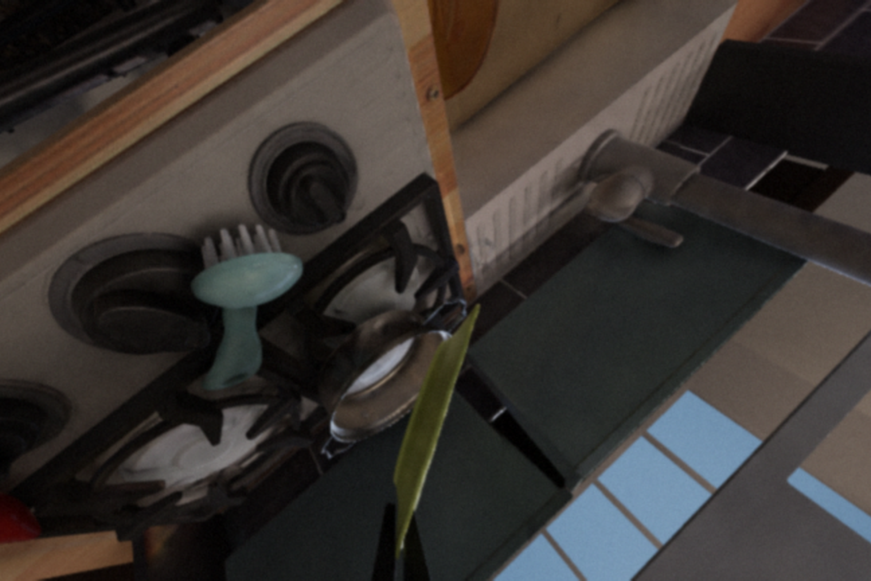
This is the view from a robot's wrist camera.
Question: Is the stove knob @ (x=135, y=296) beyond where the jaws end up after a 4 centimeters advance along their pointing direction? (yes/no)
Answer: No

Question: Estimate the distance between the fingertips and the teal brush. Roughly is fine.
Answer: Approx. 10 centimeters

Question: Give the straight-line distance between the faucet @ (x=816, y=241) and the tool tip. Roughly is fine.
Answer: Approx. 30 centimeters

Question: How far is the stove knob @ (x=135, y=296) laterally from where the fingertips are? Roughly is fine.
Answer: 9 centimeters left

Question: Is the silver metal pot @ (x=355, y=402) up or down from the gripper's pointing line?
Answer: Down

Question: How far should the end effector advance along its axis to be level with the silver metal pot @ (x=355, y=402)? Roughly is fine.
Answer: Approx. 12 centimeters

